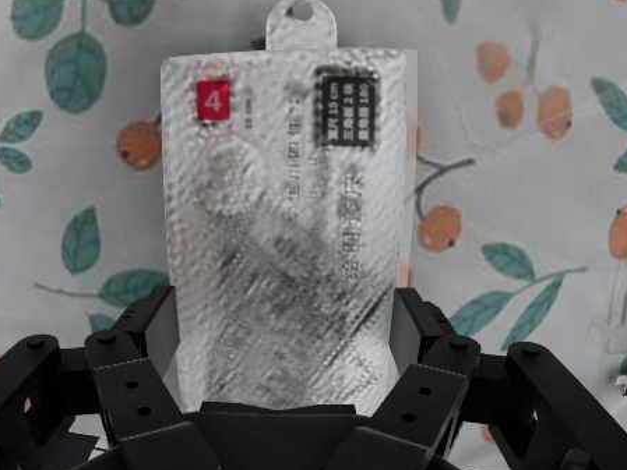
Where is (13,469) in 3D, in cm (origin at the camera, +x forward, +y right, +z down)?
(6.3, -5.5, 4.6)

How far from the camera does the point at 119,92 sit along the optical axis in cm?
16.7

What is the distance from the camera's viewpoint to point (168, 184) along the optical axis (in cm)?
13.4

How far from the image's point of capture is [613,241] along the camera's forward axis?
0.200m

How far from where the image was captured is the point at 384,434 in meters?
0.068

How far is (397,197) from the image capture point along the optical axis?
13.8 cm

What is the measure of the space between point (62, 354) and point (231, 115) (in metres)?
0.084

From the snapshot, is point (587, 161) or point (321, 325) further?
point (587, 161)

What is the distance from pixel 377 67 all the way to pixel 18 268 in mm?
185

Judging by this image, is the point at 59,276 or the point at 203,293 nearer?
the point at 203,293

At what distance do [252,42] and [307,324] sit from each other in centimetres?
11.0

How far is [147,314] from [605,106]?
21.5 cm

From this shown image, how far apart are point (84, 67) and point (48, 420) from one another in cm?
14.1

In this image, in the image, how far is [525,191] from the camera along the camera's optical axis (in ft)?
0.620

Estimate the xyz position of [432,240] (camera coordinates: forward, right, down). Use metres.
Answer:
(0.193, 0.052, 0.003)

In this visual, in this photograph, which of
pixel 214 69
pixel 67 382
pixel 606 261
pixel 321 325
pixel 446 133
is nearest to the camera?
pixel 67 382

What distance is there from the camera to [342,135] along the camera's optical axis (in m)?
0.132

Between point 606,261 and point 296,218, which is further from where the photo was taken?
point 606,261

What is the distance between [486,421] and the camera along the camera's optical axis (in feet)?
0.338

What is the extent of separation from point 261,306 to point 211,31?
109mm

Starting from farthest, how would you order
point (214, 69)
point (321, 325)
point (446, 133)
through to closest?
point (446, 133) > point (321, 325) > point (214, 69)

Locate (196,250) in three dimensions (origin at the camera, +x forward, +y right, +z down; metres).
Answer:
(0.140, -0.037, 0.005)

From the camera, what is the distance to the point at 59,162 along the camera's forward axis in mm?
173
